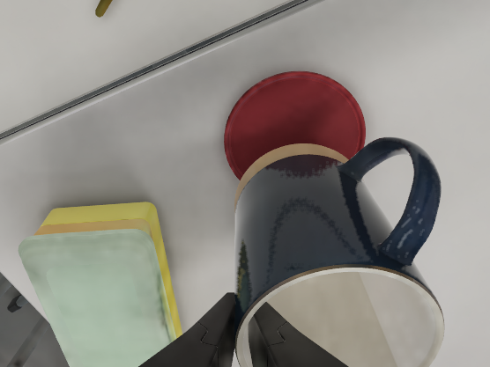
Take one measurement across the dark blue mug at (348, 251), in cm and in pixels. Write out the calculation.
True span ≈ 7.4 cm
Edge pixels: (234, 251), (418, 251)
Span in the image = 418 - 234 = 184 px
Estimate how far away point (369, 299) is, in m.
0.190
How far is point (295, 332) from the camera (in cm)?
12.2
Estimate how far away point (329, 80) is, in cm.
22.4
